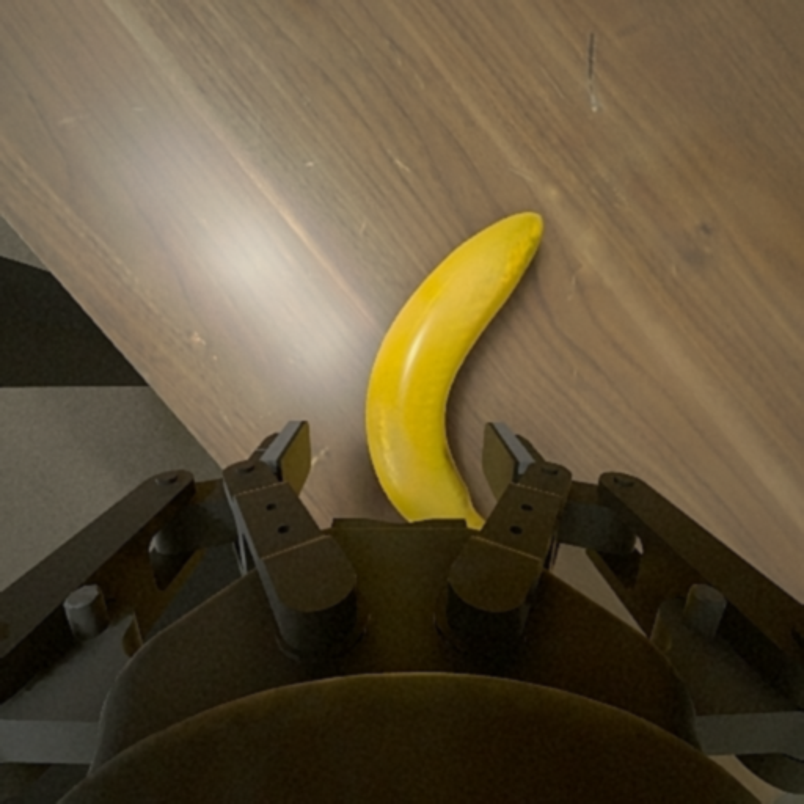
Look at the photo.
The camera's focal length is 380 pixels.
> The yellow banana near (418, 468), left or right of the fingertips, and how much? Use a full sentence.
The off-center distance of the yellow banana near (418, 468) from the gripper centerline is 0.4 inches to the right.
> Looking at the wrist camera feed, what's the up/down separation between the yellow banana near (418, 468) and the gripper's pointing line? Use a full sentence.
In the tool frame, the yellow banana near (418, 468)'s up/down displacement from the approach line is 0.6 inches down.
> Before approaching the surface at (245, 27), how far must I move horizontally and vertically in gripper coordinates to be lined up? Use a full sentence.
To center the surface at (245, 27) on the tool axis, the gripper moves 2.9 inches to the left and 7.1 inches up.
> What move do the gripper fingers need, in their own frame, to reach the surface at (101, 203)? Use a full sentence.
Your fingertips get to the surface at (101, 203) if you move the hand 5.8 inches to the left, 3.9 inches up and 2.9 inches forward.
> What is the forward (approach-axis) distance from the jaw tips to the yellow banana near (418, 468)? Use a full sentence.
The axial distance from the jaws to the yellow banana near (418, 468) is 0.3 inches.
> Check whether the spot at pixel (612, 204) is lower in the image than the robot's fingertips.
No.
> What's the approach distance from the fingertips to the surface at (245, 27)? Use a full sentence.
The gripper's remaining advance to be level with the surface at (245, 27) is 3.8 inches.
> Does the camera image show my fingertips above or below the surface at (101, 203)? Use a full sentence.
In the camera image, the fingertips are below the surface at (101, 203).
